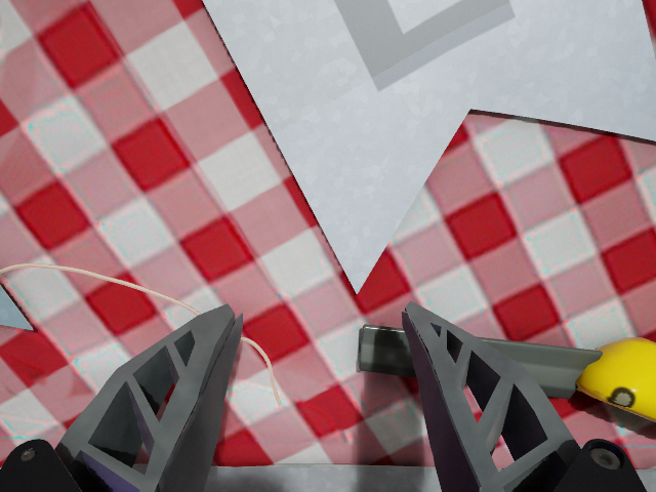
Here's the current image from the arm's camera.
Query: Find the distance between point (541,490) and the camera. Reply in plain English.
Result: The depth of point (541,490) is 111 millimetres.
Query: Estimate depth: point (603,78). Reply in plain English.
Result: Measured from the camera, point (603,78) is 167 millimetres away.
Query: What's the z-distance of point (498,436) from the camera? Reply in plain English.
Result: The distance between the lens and point (498,436) is 125 millimetres.
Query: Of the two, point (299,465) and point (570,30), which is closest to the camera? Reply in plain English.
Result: Comparing point (299,465) and point (570,30), the smaller distance from the camera belongs to point (570,30).
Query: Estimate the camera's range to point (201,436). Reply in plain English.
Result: From where the picture was taken, point (201,436) is about 117 millimetres away.
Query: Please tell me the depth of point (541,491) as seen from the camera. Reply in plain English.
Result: The distance between the lens and point (541,491) is 111 millimetres.
